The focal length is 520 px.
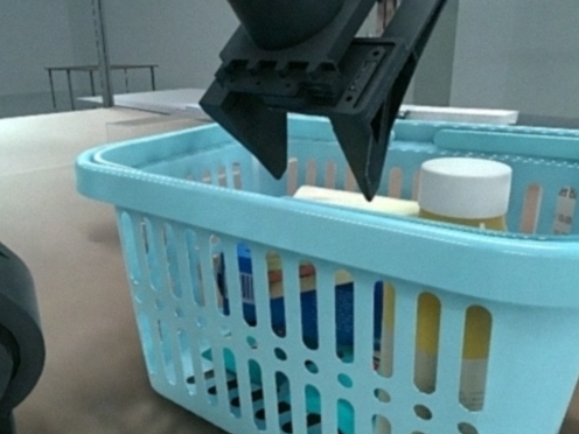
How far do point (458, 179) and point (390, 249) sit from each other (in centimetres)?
6.2

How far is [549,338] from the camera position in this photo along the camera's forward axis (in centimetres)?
20.9

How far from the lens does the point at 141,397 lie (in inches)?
14.65

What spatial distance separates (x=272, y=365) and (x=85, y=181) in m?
0.15

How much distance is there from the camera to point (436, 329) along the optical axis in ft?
0.81

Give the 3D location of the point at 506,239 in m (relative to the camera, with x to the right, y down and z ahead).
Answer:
(0.070, 0.008, 0.181)

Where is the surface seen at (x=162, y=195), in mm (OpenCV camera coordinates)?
(-65, -11, 259)

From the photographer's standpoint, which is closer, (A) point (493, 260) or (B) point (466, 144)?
(A) point (493, 260)

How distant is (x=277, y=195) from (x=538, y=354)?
301 millimetres

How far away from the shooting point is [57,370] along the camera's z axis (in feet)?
1.31

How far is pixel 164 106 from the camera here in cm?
220.5

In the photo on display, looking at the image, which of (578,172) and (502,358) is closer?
(502,358)

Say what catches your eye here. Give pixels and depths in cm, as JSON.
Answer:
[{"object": "light blue plastic basket", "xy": [556, 280], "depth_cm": 17.6}]

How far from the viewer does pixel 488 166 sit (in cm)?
25.2

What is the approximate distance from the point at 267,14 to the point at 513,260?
161mm

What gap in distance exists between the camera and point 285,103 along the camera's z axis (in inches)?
10.83

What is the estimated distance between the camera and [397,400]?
9.67 inches
